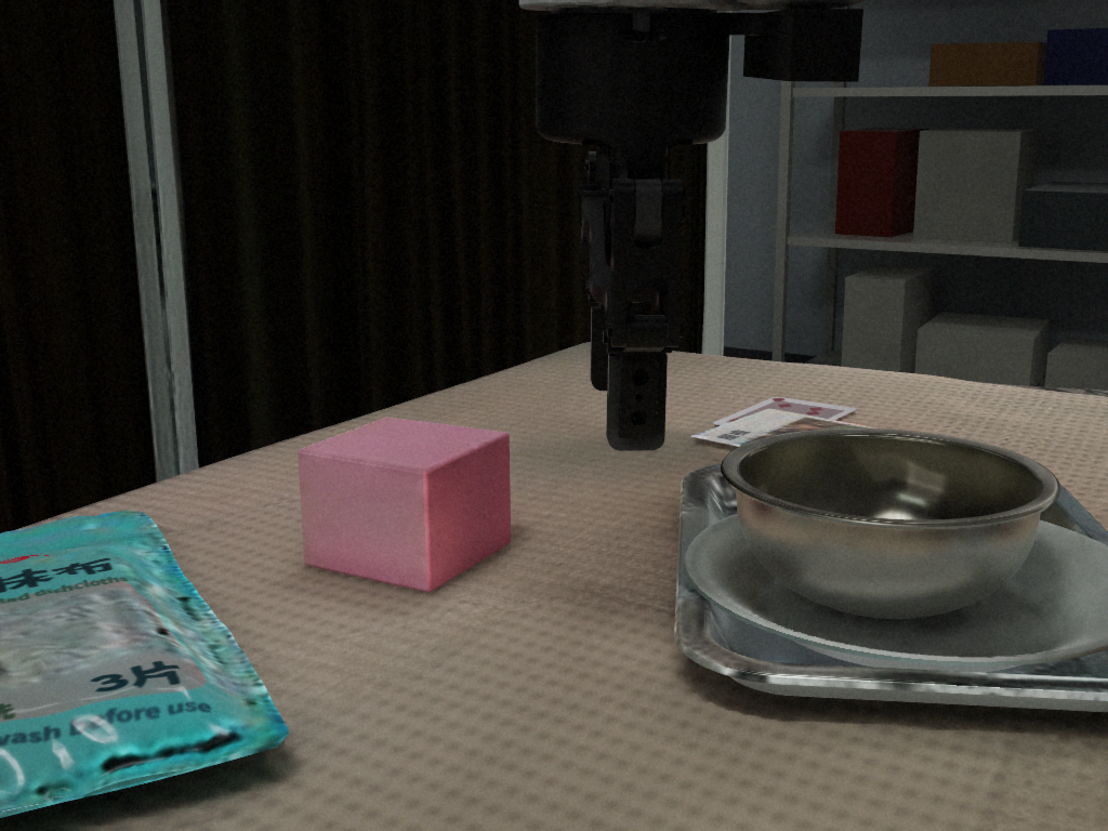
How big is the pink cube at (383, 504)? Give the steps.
Physical size ≈ 9.8 cm
Edges: (300, 504), (510, 504)
Apparent size = 510 − 300 = 210 px
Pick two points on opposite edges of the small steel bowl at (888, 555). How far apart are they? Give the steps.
Physical size ≈ 11.5 cm
Edges: (740, 523), (1038, 523)
Apparent size = 1038 − 740 = 298 px
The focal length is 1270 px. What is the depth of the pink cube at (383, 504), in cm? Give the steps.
Distance from the camera = focal length × physical size / apparent size = 1270 × 9.8 / 210 = 59.3 cm
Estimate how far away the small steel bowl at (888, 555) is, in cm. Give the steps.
Distance from the camera = focal length × physical size / apparent size = 1270 × 11.5 / 298 = 49.0 cm
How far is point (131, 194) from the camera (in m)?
1.222
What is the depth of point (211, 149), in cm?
125.2
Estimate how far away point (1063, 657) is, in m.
0.437
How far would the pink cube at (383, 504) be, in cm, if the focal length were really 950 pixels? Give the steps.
Distance from the camera = focal length × physical size / apparent size = 950 × 9.8 / 210 = 44.3 cm
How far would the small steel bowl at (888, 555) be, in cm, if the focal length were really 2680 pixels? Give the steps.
Distance from the camera = focal length × physical size / apparent size = 2680 × 11.5 / 298 = 103.4 cm
